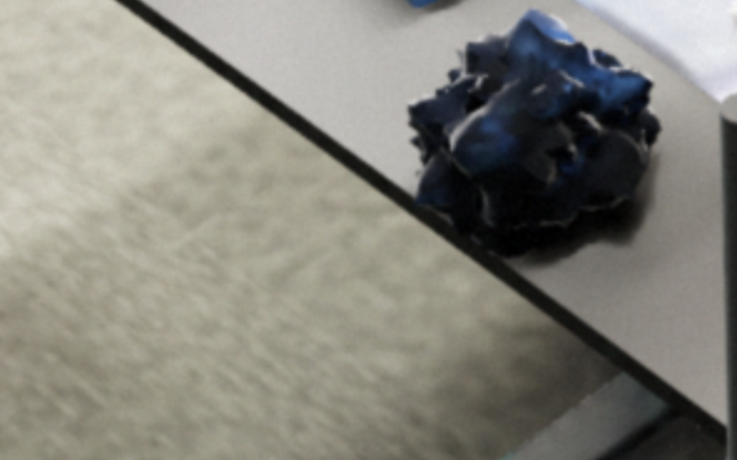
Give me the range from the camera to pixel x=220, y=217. Relative to the camera, pixel x=220, y=217 sits at a depth of 16.1 ft.
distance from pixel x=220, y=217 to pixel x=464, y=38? Pixel x=220, y=217 and pixel x=464, y=38 are 3.1 ft apart.
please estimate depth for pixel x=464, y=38 Relative to the camera, pixel x=464, y=38 sits at a depth of 13.2 ft.
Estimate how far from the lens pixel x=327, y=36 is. Pixel x=327, y=36 is at a depth of 13.3 ft.
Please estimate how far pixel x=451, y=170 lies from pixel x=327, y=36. Pixel x=451, y=170 and pixel x=327, y=36 sit about 1.1 ft from each other.
